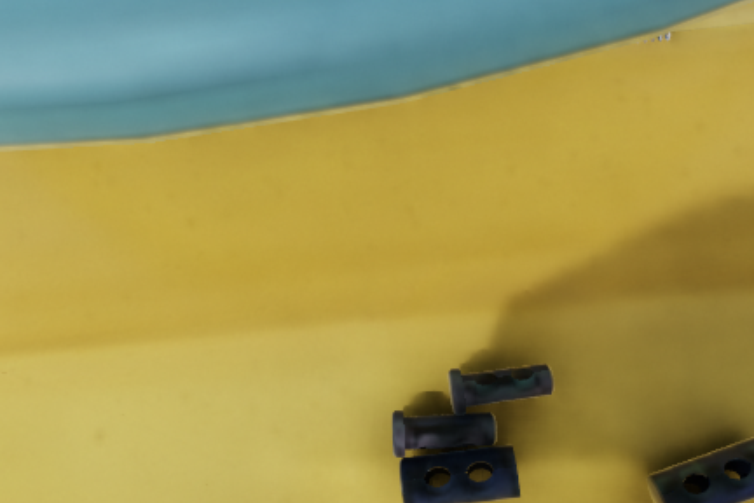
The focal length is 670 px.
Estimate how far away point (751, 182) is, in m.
0.12
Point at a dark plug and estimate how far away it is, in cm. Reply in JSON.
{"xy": [452, 427], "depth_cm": 10.7}
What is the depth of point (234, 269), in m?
0.12
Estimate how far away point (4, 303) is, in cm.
12.1
